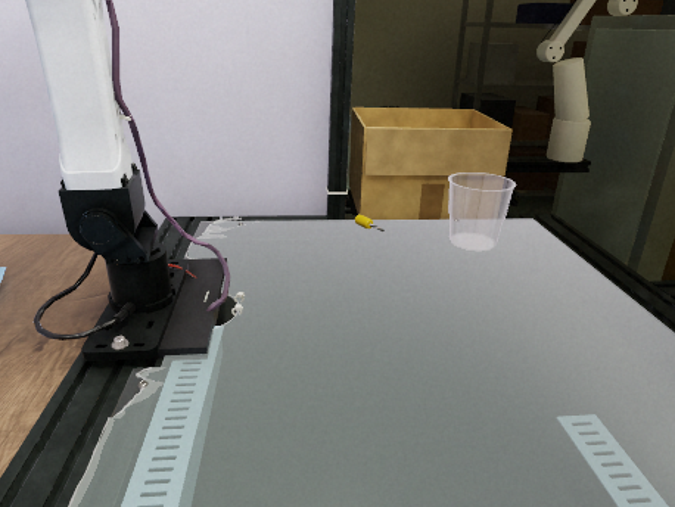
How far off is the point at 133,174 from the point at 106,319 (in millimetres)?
153

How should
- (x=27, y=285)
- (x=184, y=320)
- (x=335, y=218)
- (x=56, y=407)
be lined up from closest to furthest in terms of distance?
(x=56, y=407), (x=184, y=320), (x=27, y=285), (x=335, y=218)

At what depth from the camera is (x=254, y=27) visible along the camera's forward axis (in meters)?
0.75

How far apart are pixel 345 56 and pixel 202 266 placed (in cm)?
37.3

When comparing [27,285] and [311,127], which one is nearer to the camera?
[27,285]

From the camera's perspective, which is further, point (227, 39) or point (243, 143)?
point (243, 143)

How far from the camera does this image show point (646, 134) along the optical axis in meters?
1.56

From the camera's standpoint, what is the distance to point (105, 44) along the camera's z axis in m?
0.45

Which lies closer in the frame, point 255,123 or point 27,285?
point 27,285

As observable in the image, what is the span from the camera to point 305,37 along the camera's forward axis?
30.07 inches

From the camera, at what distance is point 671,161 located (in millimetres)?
1505

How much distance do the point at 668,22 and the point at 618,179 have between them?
479 mm

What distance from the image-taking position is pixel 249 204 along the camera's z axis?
86.5cm

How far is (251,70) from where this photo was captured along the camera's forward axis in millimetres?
776

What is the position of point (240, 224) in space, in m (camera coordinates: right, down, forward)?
(-0.158, -0.047, 0.822)

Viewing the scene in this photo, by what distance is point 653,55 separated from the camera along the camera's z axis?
1.51m

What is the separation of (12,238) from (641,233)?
1717 mm

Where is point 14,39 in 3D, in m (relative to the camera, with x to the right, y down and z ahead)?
(-0.467, -0.310, 0.731)

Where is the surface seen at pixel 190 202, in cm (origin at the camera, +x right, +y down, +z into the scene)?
(-24.9, -8.6, 85.4)

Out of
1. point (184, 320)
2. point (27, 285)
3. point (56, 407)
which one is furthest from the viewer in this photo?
point (27, 285)

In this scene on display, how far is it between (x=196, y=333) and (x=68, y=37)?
293 millimetres

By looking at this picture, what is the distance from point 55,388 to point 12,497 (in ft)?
0.37

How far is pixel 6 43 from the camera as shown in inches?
28.85
